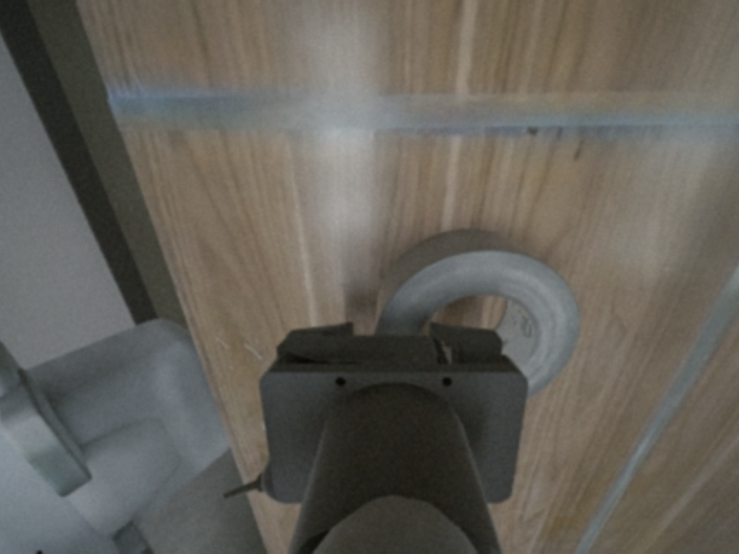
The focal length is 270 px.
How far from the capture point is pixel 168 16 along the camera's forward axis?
16.2 centimetres

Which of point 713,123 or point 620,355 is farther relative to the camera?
point 620,355

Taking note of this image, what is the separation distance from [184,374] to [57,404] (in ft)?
0.494

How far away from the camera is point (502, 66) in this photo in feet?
0.508

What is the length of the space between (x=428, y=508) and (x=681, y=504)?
0.534 metres

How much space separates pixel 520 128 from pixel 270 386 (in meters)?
0.202

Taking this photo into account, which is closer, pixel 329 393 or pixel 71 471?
pixel 329 393

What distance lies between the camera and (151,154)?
7.66 inches

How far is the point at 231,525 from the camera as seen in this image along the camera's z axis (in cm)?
103.9

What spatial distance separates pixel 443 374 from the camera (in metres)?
0.099

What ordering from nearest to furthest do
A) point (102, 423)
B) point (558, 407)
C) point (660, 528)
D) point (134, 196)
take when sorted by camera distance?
point (558, 407), point (660, 528), point (102, 423), point (134, 196)

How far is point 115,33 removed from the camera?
16.8 cm

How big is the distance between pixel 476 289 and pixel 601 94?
0.468ft

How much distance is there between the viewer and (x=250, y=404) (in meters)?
0.289

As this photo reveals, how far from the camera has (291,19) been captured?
0.157 m

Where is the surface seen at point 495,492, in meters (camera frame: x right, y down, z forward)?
(0.056, 0.092, 0.112)

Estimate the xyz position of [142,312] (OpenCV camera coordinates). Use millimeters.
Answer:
(-965, 154, 1271)

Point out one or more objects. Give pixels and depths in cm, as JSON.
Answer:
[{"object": "gray tape roll", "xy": [537, 291], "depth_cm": 15.9}]
